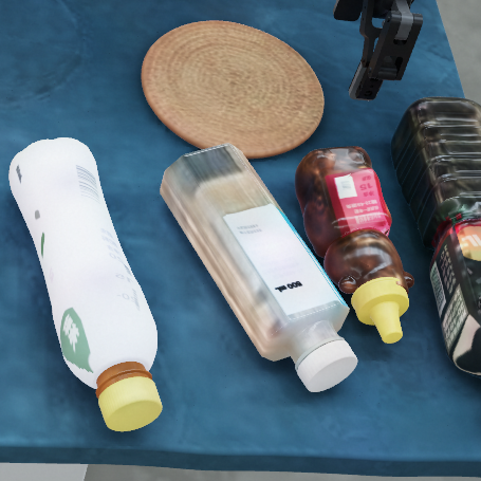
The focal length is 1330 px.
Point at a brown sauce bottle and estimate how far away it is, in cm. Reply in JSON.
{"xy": [339, 213], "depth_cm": 98.1}
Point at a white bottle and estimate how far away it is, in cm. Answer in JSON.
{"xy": [63, 205], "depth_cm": 92.6}
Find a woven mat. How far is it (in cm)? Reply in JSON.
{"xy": [267, 90], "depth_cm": 110.7}
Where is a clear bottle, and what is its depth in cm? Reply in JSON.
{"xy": [204, 193], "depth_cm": 96.6}
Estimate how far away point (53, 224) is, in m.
0.92
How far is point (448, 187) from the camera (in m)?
1.00
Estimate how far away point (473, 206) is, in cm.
98.9
